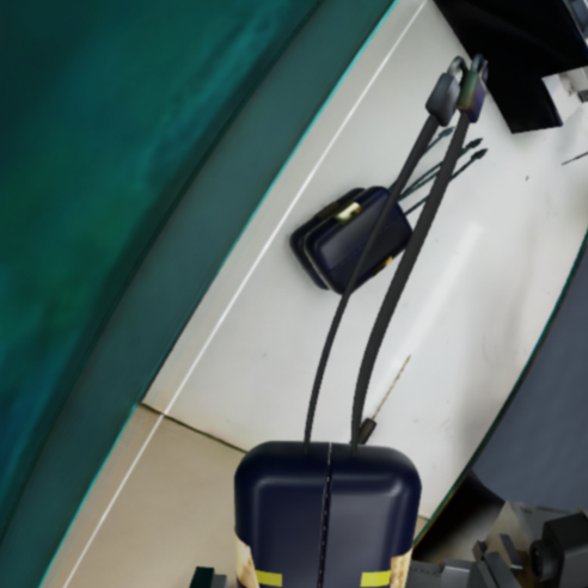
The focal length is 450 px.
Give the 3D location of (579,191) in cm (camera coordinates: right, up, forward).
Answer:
(37.7, 13.1, 50.8)

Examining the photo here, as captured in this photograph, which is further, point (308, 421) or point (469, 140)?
point (469, 140)

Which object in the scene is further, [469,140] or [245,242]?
[469,140]

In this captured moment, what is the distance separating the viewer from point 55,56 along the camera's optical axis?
0.315m

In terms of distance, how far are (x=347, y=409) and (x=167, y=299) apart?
20.7 cm

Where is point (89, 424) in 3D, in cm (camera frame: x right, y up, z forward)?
(-18.3, -11.9, 36.9)

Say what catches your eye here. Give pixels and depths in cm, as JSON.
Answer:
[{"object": "screw feeder", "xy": [491, 2], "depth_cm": 34.1}]

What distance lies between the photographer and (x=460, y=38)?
1.342 ft

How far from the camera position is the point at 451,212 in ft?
1.462

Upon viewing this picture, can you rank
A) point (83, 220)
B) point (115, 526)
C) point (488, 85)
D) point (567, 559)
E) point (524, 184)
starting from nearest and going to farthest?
1. point (567, 559)
2. point (83, 220)
3. point (115, 526)
4. point (488, 85)
5. point (524, 184)

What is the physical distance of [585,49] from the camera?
29.6 centimetres

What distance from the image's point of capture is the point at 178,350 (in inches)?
15.05

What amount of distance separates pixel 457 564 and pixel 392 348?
0.296m

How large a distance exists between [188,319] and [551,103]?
15.93 inches

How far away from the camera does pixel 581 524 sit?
135 millimetres

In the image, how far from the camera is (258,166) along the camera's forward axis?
38.0 cm

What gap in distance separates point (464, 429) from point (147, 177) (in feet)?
1.448

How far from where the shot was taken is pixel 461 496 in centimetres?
55.3
